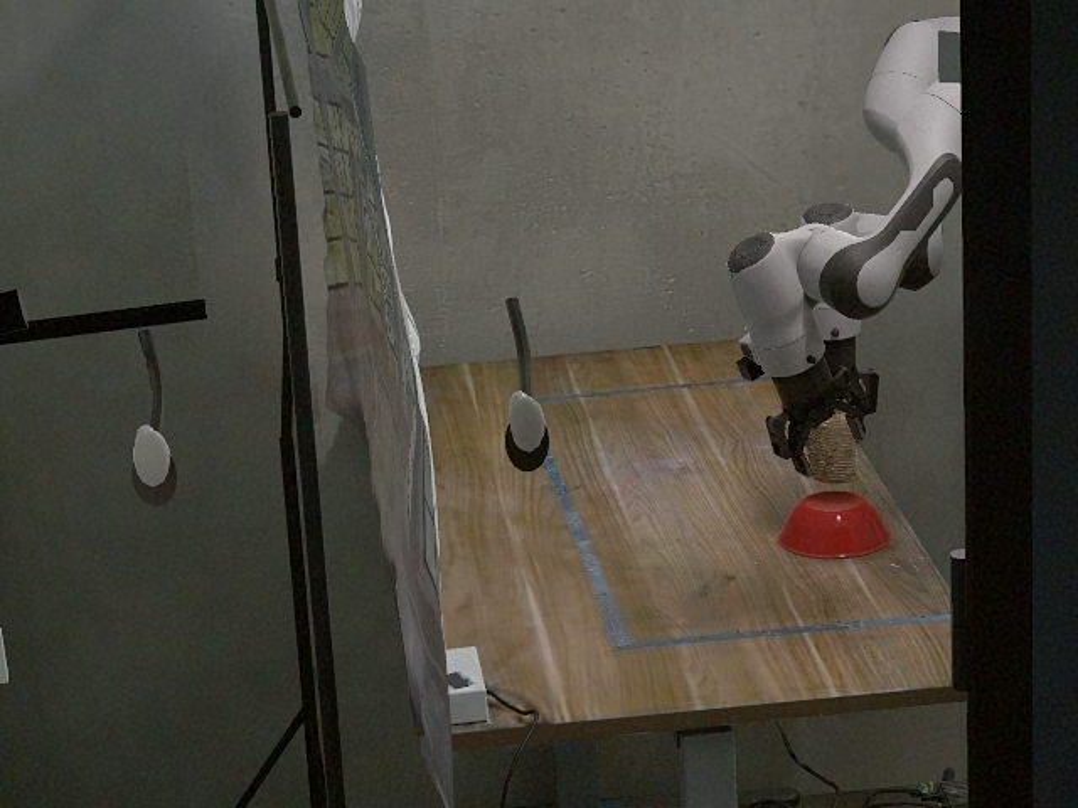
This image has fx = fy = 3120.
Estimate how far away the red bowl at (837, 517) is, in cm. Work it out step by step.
Real span ~ 14.4 cm
Edge pixels: (783, 526), (885, 526)
Apparent span = 885 - 783 = 102 px
Depth = focal length * real span / apparent span = 3120 * 14.4 / 102 = 440.5 cm
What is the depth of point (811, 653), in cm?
406.5
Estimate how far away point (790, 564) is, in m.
4.360
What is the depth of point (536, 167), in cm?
521.0
